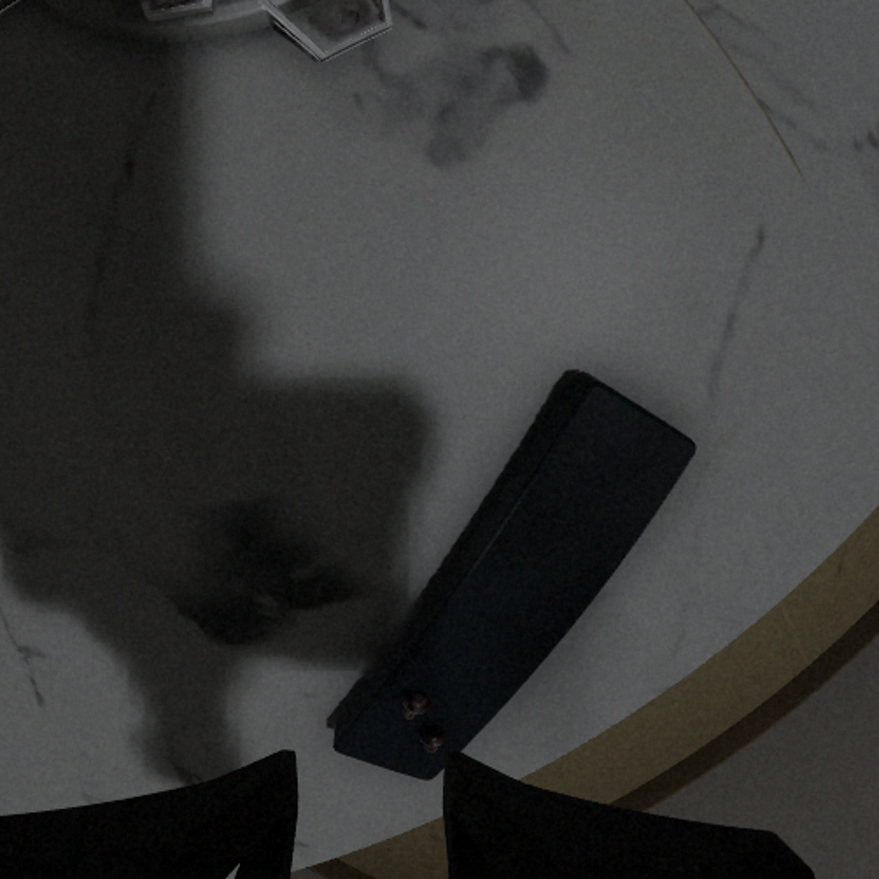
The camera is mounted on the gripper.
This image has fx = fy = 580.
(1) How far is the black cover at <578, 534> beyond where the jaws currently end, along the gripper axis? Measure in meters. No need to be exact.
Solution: 0.02 meters
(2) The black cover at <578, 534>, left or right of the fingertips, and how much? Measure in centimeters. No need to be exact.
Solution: 5 centimeters right
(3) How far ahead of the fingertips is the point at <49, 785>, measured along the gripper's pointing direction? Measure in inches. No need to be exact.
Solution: 3 inches
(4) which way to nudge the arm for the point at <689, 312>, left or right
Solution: Right
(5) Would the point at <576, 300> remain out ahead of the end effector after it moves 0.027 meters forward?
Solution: No
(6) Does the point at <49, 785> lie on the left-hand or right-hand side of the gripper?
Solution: Left
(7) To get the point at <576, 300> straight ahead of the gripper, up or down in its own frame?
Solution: Up
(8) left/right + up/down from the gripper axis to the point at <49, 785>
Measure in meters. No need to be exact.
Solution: 0.13 meters left; 0.07 meters down
